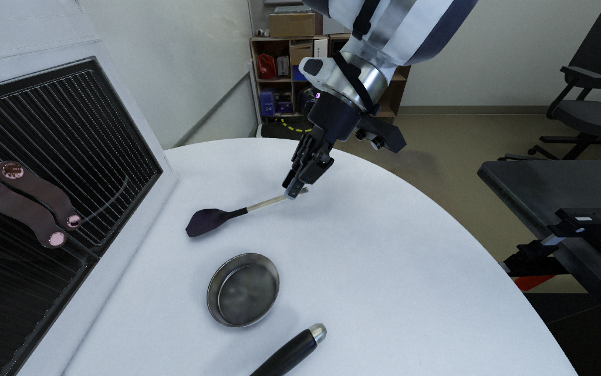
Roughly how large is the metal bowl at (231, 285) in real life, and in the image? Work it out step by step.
Actual size: about 9.1 cm
Edges: (213, 275), (272, 305)
Size in the image = sqrt((272 - 213)^2 + (305 - 275)^2) = 66 px
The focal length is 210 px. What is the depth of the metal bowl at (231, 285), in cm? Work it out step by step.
Distance from the camera = focal length * actual size / size in the image = 210 * 9.1 / 66 = 29.0 cm
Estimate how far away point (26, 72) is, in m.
0.213
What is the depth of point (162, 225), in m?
0.381
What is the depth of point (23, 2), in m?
0.213
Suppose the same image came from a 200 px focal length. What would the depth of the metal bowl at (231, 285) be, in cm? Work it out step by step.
Distance from the camera = focal length * actual size / size in the image = 200 * 9.1 / 66 = 27.6 cm
